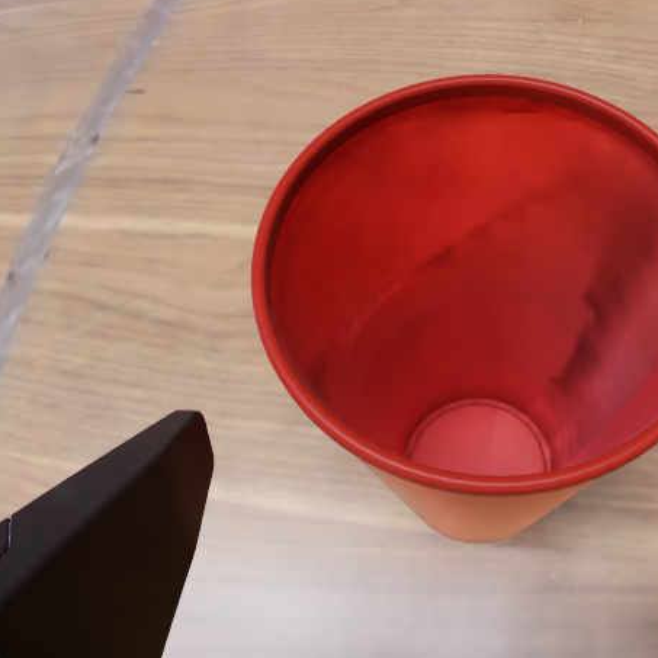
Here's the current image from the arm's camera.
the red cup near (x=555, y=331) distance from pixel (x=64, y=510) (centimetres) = 14
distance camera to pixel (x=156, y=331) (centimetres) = 26
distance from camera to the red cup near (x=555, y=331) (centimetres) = 17
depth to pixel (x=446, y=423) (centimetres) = 22
